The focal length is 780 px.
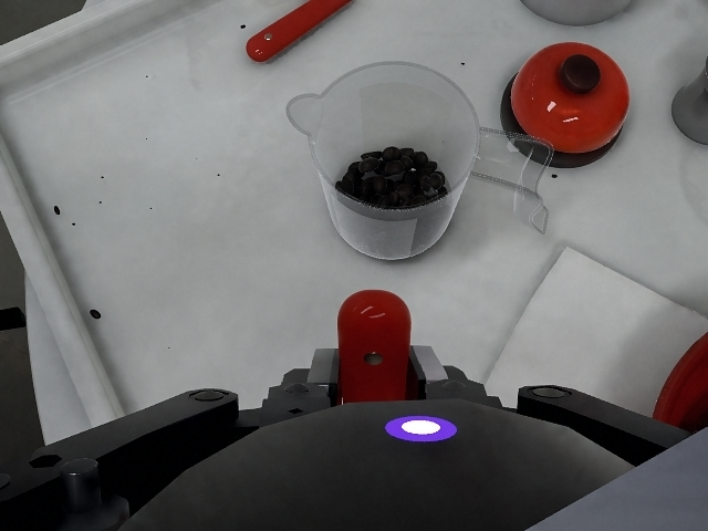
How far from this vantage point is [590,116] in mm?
420

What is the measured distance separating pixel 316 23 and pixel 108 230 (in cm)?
18.0

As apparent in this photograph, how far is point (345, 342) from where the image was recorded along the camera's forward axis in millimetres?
184

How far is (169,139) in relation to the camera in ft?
1.515

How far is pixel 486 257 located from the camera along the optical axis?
0.431 m

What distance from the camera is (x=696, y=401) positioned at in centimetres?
38.5

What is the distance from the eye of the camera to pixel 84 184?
45.3 centimetres

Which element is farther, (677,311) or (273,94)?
(273,94)

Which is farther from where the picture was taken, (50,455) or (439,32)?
(439,32)

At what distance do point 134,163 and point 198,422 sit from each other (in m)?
0.341

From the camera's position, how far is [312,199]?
0.446 meters

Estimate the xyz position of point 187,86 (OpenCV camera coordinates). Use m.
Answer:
(-0.102, -0.109, 0.474)

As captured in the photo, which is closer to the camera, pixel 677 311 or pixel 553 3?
pixel 677 311

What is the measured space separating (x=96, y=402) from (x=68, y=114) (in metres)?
0.186

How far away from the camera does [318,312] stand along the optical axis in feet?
1.385

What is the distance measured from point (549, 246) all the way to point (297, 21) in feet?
0.673

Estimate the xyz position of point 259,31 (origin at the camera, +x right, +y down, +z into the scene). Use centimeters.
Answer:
(-5.9, -14.7, 48.7)
